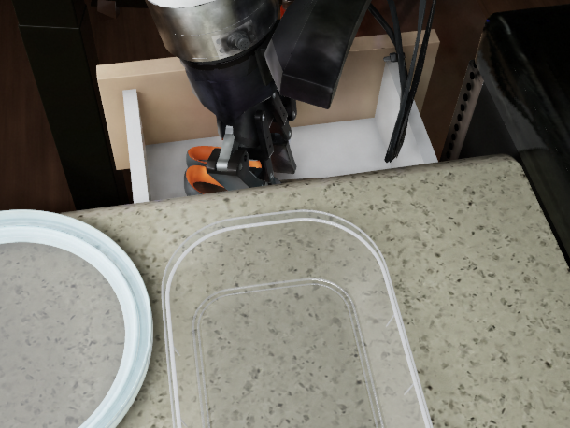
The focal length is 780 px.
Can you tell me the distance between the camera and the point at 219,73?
0.554 m

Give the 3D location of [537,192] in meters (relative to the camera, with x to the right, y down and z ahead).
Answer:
(0.181, -0.015, 0.567)

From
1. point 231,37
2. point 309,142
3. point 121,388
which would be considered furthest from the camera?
point 309,142

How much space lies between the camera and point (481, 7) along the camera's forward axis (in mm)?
2007

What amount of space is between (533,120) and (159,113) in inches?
13.23

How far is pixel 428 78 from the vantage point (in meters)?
0.753

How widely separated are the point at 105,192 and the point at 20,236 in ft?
2.491

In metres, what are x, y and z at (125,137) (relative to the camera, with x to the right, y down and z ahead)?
(-0.151, -0.072, 0.738)

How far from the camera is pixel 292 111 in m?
0.680

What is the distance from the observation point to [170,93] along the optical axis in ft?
2.304

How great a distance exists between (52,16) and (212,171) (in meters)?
0.494

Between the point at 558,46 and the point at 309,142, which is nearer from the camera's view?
the point at 558,46

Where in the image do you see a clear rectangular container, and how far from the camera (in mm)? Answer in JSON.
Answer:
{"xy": [293, 376], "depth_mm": 477}

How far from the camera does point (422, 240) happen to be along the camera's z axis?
1.781 ft

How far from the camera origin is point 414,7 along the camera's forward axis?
1.999 m

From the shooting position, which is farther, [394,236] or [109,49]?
[109,49]

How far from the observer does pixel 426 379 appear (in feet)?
1.584
